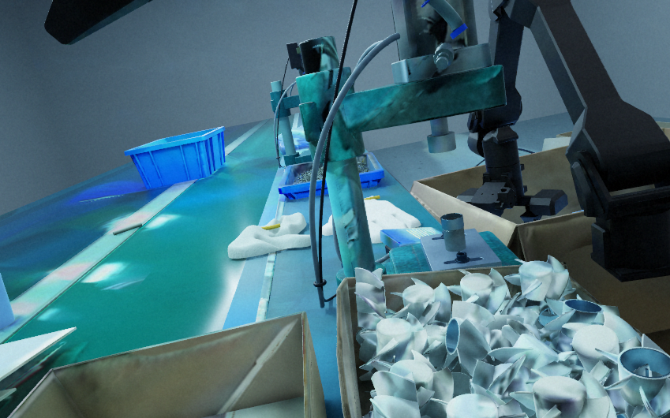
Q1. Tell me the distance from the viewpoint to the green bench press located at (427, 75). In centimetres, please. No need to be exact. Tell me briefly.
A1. Somewhere near 40 centimetres.

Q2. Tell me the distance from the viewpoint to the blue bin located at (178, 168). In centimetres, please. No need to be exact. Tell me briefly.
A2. Somewhere near 163 centimetres.

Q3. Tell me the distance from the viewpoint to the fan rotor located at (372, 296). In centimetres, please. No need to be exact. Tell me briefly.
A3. Somewhere near 34 centimetres.

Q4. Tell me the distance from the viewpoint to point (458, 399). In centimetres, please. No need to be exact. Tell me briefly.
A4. Somewhere near 23 centimetres.

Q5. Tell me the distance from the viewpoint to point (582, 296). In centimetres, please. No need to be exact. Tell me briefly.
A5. Somewhere near 35 centimetres.

